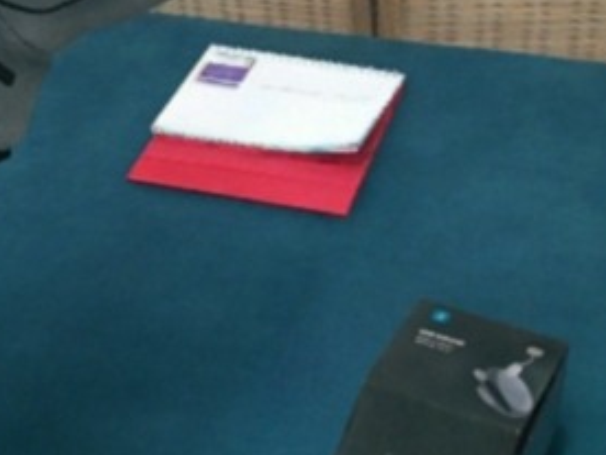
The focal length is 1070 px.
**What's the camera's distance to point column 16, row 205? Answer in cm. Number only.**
99.1

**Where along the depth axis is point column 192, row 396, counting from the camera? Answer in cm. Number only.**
81.2

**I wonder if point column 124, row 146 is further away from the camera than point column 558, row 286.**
yes

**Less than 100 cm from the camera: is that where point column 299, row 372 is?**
yes

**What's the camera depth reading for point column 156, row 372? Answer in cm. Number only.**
83.2

